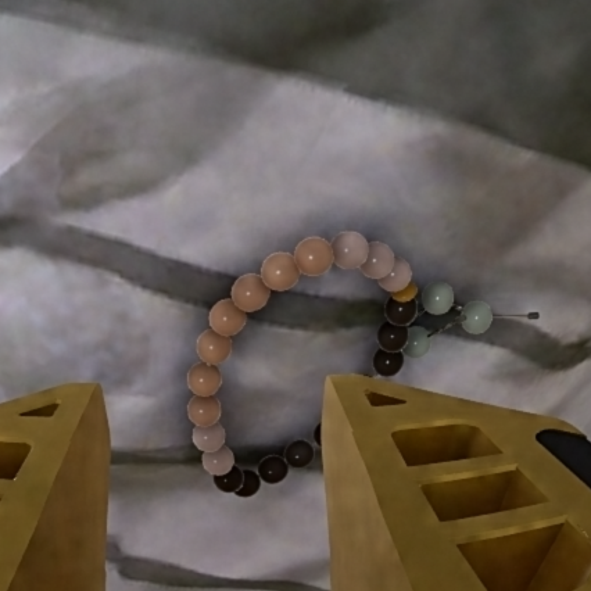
- the surface at (x=386, y=310) z distance from camera: 155 mm
- the surface at (x=551, y=569) z distance from camera: 55 mm
- the surface at (x=272, y=479) z distance from camera: 171 mm
- the surface at (x=89, y=504) z distance from camera: 79 mm
- the surface at (x=357, y=480) z distance from camera: 70 mm
- the surface at (x=273, y=280) z distance from camera: 133 mm
- straight-line distance the surface at (x=272, y=479) to the surface at (x=386, y=310): 56 mm
